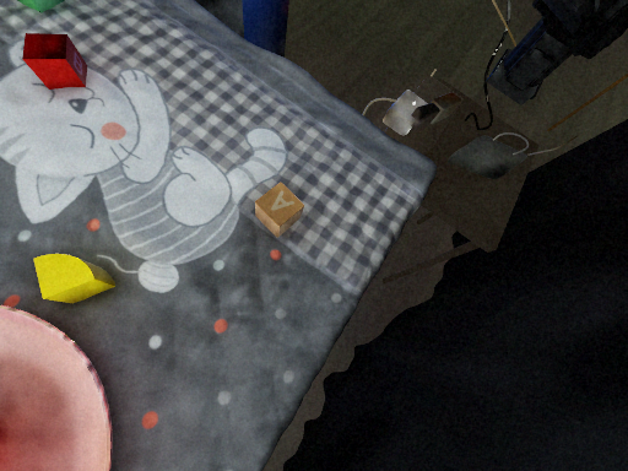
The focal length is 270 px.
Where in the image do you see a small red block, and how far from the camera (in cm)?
(55, 71), 22.9 cm

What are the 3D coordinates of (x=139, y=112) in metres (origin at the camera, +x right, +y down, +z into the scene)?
(-0.165, -0.116, 0.251)

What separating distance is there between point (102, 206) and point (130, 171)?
38 mm

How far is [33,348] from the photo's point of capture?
6.84 inches

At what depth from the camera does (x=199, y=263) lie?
21.4cm

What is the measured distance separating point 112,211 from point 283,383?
191 mm

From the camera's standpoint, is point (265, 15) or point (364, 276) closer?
point (364, 276)

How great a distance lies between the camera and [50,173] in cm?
21.5

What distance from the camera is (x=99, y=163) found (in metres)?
0.225

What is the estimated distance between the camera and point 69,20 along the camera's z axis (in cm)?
26.8

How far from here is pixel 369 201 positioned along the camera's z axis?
0.863 ft

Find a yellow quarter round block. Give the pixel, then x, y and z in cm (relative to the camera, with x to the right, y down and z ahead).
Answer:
[71,277], at (-15.5, 2.7, 17.0)

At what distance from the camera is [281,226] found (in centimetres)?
21.2

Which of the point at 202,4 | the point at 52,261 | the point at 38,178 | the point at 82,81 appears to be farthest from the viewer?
the point at 202,4

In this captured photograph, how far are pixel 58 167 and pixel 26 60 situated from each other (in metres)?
0.091

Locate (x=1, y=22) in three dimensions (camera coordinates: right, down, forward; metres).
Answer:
(-0.296, -0.202, 0.253)

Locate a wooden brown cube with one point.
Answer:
(277, 202)

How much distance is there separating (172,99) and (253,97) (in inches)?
3.08

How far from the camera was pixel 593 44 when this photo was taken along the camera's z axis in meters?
0.284

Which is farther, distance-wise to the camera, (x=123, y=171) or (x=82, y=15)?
(x=82, y=15)
